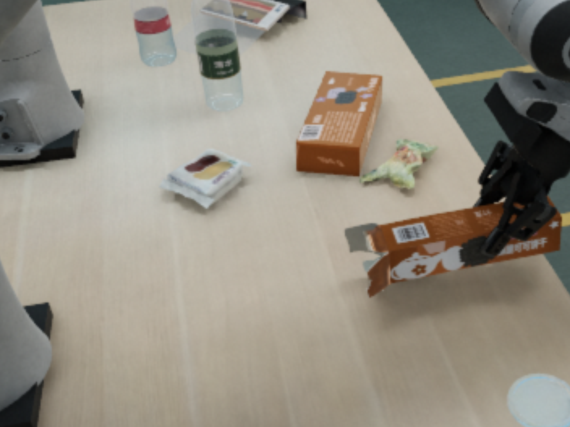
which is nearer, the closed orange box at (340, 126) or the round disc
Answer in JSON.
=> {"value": "round disc"}
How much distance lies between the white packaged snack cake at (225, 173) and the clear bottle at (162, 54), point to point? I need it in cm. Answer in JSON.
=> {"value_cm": 40.0}
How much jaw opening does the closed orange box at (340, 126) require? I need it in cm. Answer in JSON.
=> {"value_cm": 10.0}
